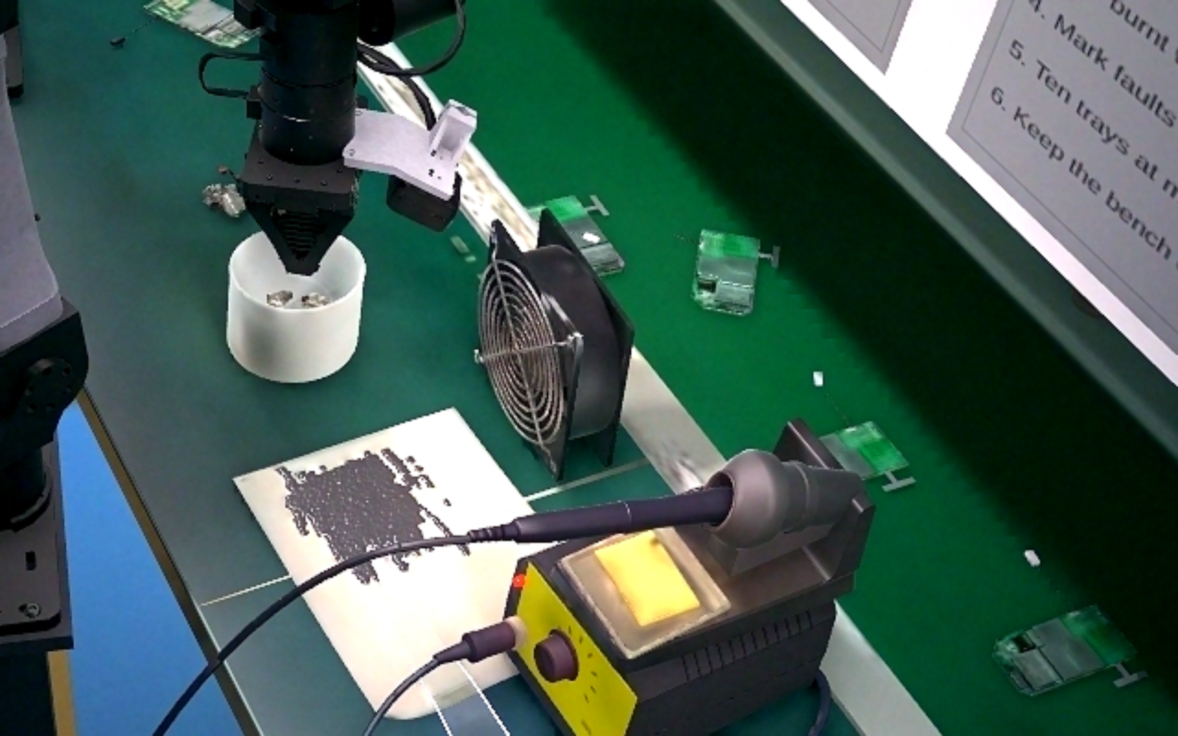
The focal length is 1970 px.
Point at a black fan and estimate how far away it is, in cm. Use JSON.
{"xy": [523, 352], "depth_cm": 122.7}
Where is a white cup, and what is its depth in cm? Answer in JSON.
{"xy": [258, 269], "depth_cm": 129.3}
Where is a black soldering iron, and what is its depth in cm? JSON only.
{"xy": [650, 517], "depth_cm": 101.2}
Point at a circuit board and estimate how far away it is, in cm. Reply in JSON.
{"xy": [716, 275], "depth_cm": 143.8}
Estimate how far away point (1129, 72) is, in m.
0.82
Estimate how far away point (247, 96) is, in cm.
116.3
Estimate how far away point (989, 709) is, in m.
1.18
